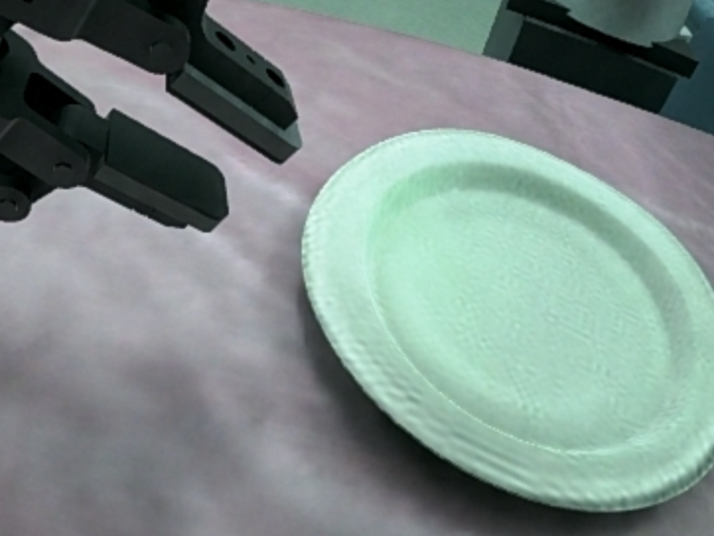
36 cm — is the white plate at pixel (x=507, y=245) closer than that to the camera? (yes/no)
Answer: Yes
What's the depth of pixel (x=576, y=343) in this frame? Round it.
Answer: Around 24 cm
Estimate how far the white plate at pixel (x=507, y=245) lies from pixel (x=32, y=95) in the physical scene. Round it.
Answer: Around 19 cm
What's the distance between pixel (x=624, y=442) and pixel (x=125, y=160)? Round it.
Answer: Around 18 cm
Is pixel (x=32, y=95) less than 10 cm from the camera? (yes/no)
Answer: No
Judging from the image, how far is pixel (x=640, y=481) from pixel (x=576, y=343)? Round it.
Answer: Around 7 cm
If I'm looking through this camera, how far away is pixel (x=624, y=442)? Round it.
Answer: Around 21 cm
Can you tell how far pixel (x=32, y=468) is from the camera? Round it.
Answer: Around 16 cm
